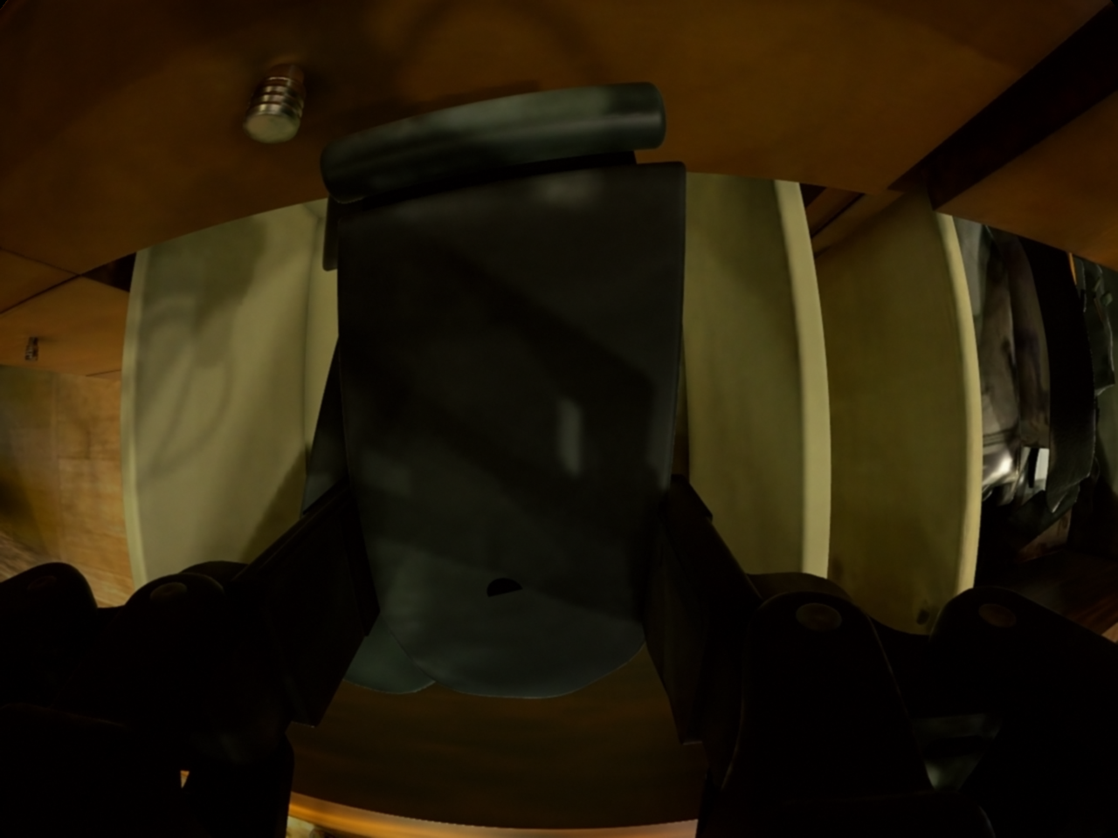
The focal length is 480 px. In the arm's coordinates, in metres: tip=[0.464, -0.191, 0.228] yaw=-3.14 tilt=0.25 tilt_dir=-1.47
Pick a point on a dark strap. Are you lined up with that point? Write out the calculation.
Dark strap: at (1064, 301)
Spot straight below the gripper: (556, 460)
Error right in the picture ≈ 0.262 m
Error up in the picture ≈ 0.082 m
Picture right, in the arm's axes = (cos(yaw), sin(yaw)) = (cos(-3.14), sin(-3.14)) = (-1.000, -0.002)
Picture up, in the arm's axes = (-sin(yaw), cos(yaw)) = (0.002, -1.000)
Move = error right · picture right + error up · picture up = 0.262 · (-1.000, -0.002) + 0.082 · (0.002, -1.000) = (-0.262, -0.083) m
Goal = tip + move = (0.464, -0.191) + (-0.262, -0.083) = (0.202, -0.274) m
Distance to move = √((-0.262)² + (-0.083)²) = 0.275 m
Lined up (within 0.02 m)? 0.275 ≥ 0.02, so no
